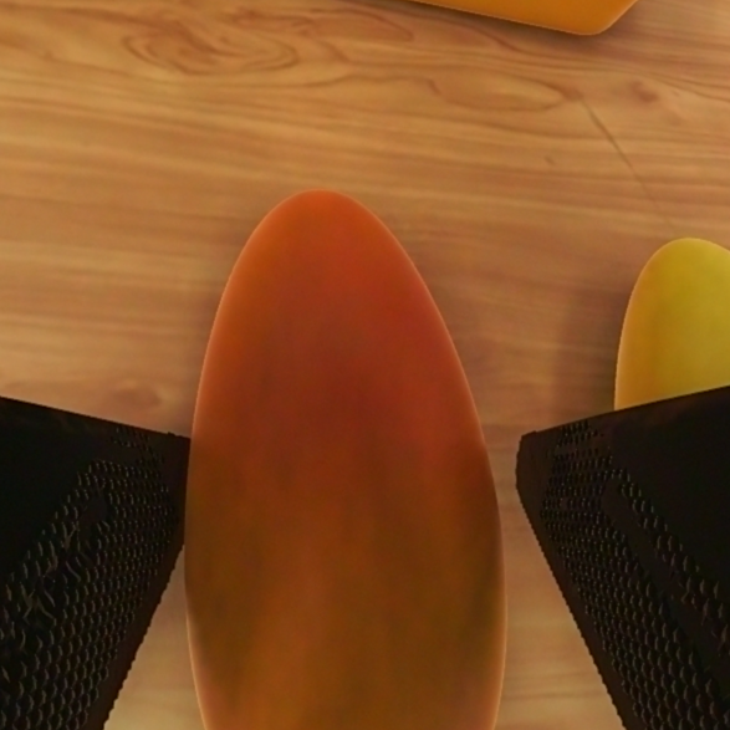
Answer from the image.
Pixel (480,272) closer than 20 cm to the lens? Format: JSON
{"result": true}
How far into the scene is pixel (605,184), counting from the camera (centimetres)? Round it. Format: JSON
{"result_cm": 15}
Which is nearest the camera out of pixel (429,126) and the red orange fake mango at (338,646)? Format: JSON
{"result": "red orange fake mango at (338,646)"}
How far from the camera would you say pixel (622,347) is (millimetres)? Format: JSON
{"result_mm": 114}
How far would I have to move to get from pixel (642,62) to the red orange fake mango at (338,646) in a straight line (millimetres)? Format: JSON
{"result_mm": 201}
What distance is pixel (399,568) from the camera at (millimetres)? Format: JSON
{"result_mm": 63}
